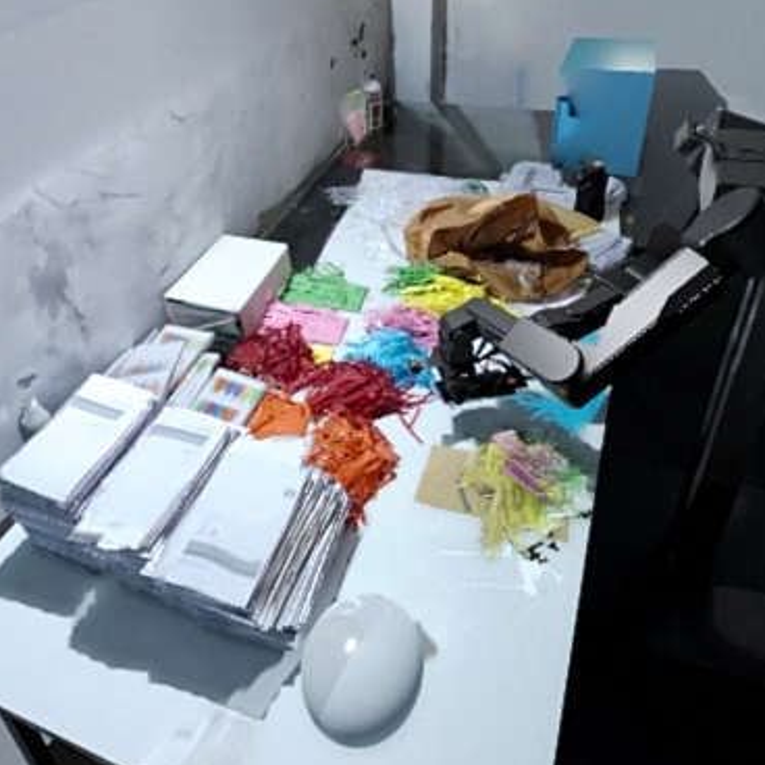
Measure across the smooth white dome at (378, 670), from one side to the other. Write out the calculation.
Physical size ≈ 19.4 cm
Edge pixels: (301, 670), (424, 670)
Size in pixels = 424 - 301 = 123 px
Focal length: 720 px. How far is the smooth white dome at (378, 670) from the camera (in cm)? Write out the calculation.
Depth = focal length · physical size / size in pixels = 720 · 19.4 / 123 = 113.6 cm
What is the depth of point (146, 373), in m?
1.773
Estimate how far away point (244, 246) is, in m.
2.183
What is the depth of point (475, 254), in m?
2.188
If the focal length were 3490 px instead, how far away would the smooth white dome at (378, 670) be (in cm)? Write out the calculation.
Depth = focal length · physical size / size in pixels = 3490 · 19.4 / 123 = 550.5 cm
